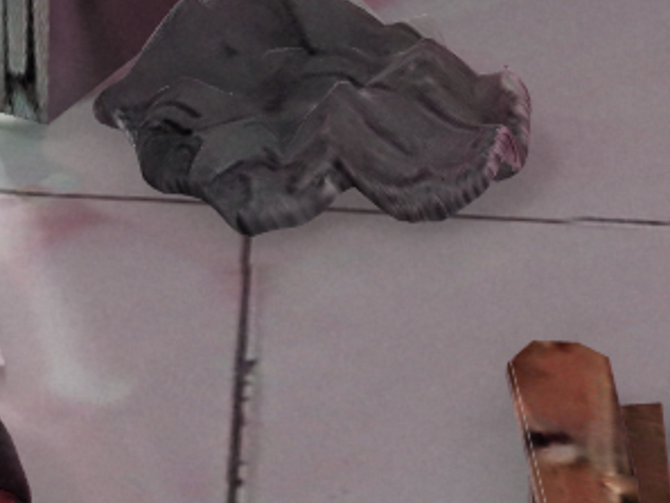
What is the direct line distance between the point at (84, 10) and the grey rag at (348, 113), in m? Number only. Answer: 0.14
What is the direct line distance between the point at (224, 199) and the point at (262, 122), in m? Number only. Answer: 0.04
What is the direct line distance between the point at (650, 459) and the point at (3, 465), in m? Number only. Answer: 0.24
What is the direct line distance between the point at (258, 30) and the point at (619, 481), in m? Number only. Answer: 0.36
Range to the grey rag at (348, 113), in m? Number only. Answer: 1.30
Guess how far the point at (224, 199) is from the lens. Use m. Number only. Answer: 1.29
